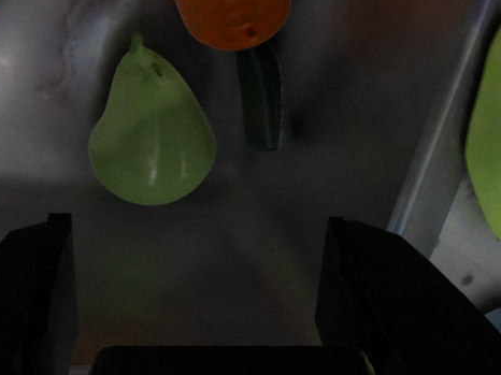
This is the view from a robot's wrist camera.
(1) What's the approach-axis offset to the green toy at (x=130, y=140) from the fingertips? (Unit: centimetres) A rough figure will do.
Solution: 6 centimetres.
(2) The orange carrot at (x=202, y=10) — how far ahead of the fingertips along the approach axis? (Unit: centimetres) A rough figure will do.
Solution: 6 centimetres.
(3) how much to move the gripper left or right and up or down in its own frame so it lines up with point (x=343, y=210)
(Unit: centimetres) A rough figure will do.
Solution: Right by 4 centimetres / down by 2 centimetres.
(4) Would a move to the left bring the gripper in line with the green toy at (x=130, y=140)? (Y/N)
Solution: Y.
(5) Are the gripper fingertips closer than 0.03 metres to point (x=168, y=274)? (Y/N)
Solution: N.
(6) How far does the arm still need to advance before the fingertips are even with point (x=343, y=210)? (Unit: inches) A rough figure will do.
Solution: 2 inches.
